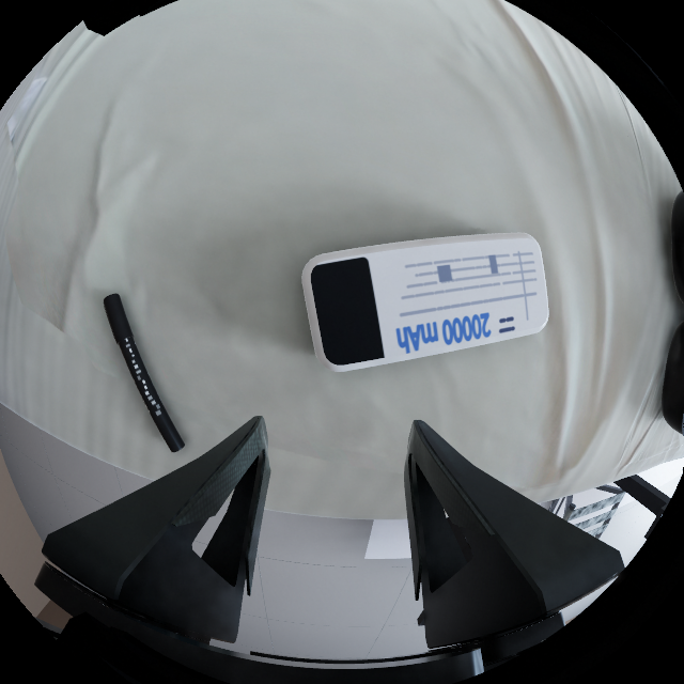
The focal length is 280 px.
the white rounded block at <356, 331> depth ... 15.2 cm
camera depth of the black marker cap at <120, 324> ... 17.6 cm
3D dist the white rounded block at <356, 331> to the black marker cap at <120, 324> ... 18.4 cm
